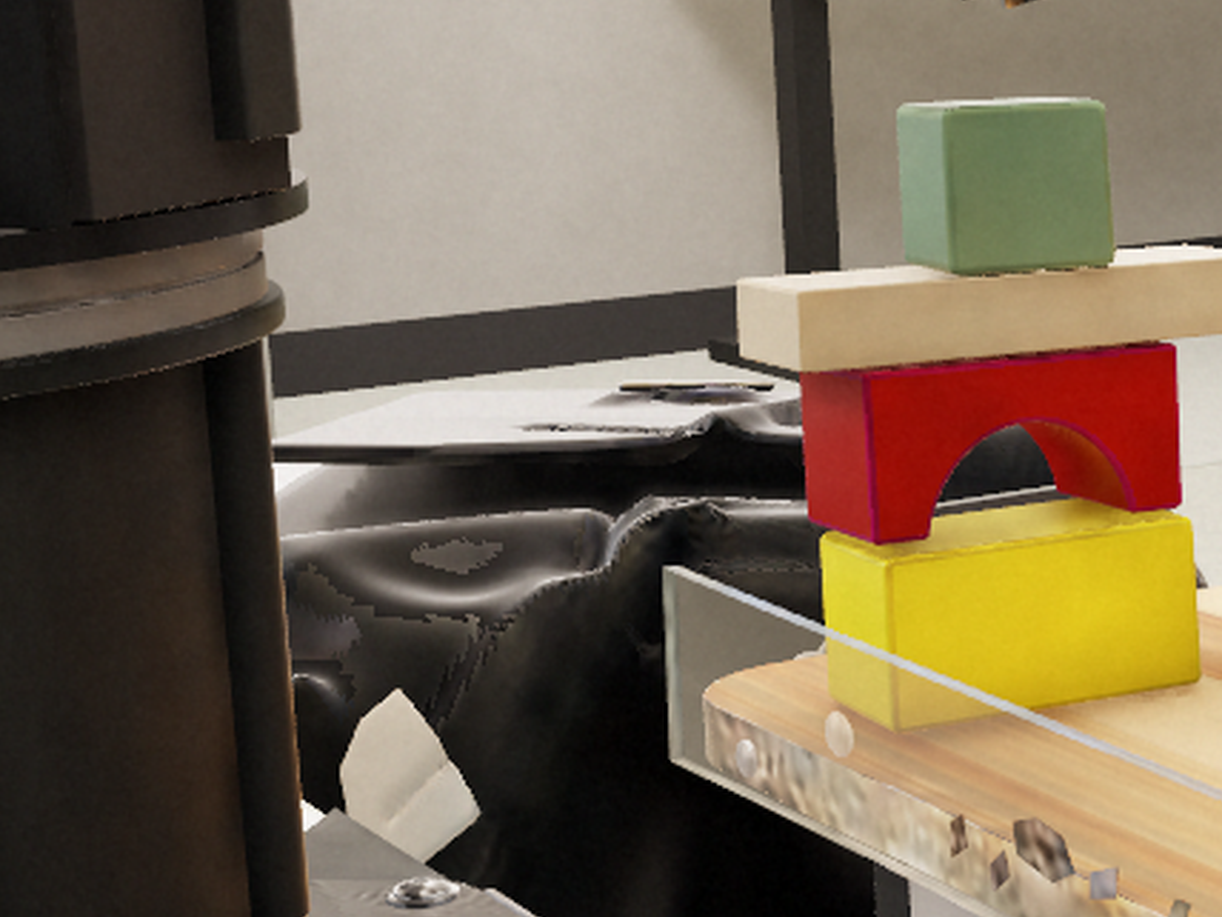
Set the gripper width for the green block at [1043, 192]: how wide is it? (Unit: m) Roughly is fine. 0.04 m, roughly.
What's the range from the camera to the green block at [1043, 192]? (Unit: m) Roughly is fine. It's 0.51 m away.
What's the depth to the natural wood plank? (Unit: m) Roughly is fine. That's 0.52 m.
What is the true 3D distance from the natural wood plank at [1157, 304] to the green block at [1043, 192]? (Unit: m) Roughly is fine. Just about 0.03 m.
